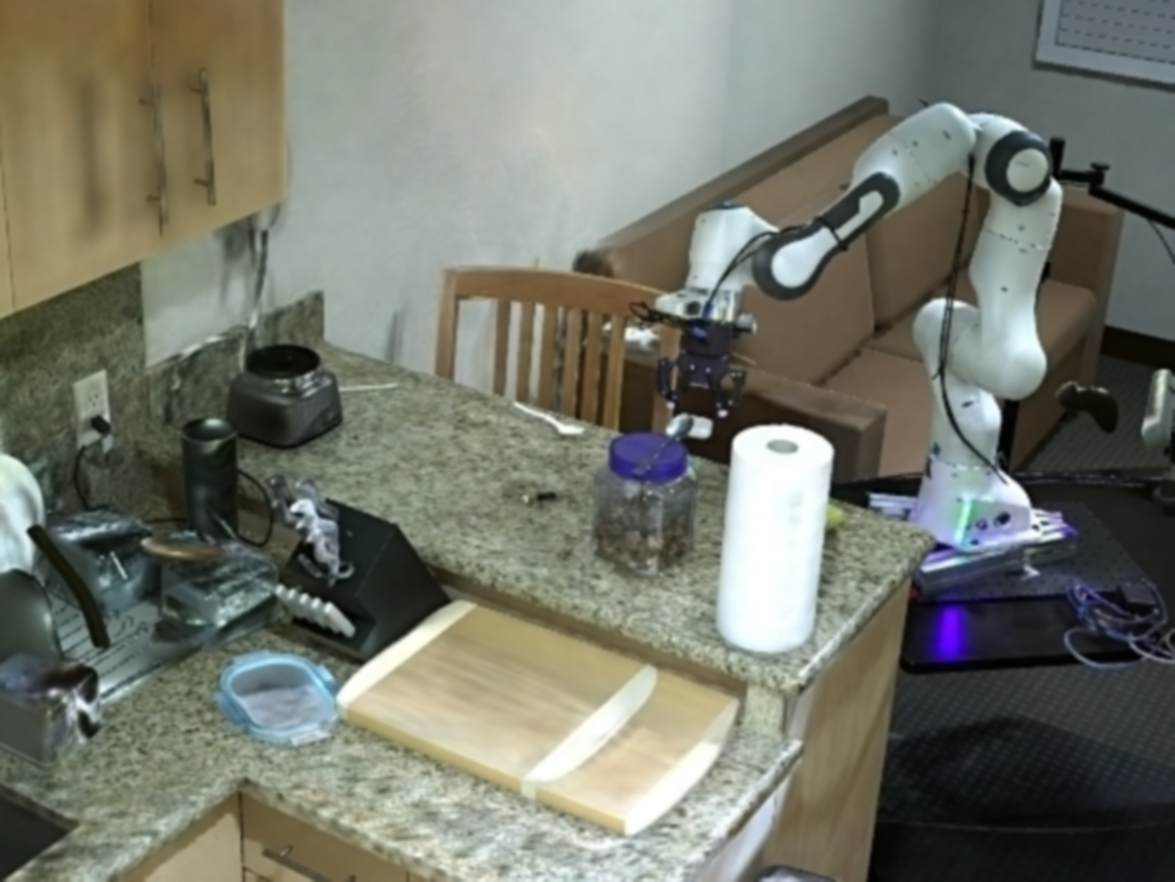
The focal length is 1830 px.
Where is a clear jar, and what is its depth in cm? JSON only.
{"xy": [661, 511], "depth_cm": 258.1}
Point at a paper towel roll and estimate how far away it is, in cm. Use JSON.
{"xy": [781, 598], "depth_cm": 242.7}
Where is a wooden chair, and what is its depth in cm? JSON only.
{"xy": [515, 285], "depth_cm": 351.4}
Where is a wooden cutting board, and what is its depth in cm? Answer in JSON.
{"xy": [627, 766], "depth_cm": 236.5}
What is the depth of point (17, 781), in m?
2.341
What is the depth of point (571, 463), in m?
2.946
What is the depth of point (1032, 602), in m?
3.037
